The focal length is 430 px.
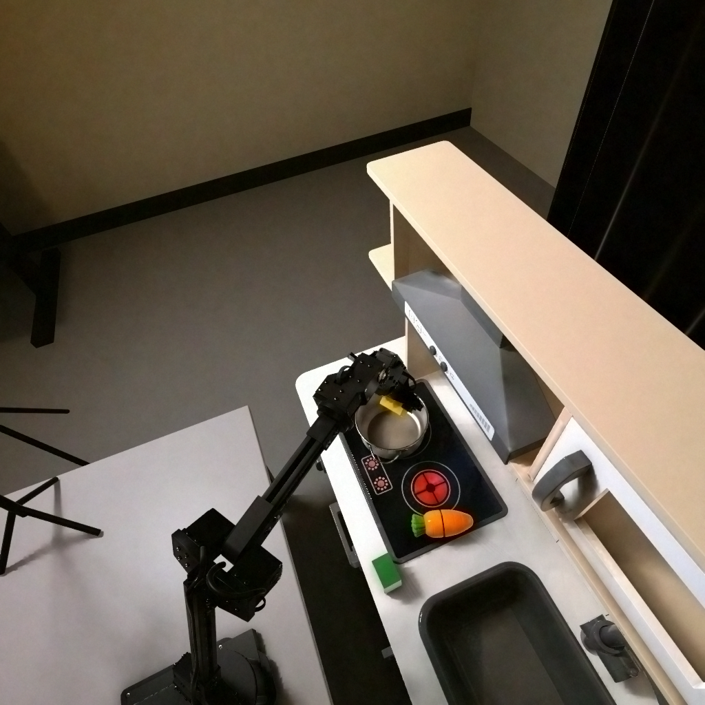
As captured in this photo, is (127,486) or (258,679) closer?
(258,679)

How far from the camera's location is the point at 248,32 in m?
1.871

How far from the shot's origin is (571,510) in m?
0.362

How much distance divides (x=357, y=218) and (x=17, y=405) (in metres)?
1.598

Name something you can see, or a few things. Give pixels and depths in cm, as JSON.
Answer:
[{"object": "green block", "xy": [387, 568], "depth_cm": 58.4}, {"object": "carrot", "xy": [458, 523], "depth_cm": 61.1}]

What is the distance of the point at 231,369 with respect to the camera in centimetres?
158.4

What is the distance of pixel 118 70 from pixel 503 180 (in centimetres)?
181.4

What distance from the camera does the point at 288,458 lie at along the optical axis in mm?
1341

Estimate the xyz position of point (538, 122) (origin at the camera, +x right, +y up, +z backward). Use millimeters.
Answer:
(891, 1102, -2059)

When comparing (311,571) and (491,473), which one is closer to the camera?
(491,473)

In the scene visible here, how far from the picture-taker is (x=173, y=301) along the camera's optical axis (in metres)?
1.848

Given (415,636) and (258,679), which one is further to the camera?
(258,679)

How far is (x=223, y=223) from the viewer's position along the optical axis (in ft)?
7.149

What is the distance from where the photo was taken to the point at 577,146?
3.909ft

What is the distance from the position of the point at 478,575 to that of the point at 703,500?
40.4cm

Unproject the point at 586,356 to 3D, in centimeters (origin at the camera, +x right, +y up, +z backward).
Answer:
(18.2, -0.3, -33.4)

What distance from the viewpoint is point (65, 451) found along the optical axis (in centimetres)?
143.2

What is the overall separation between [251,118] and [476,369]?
6.983 feet
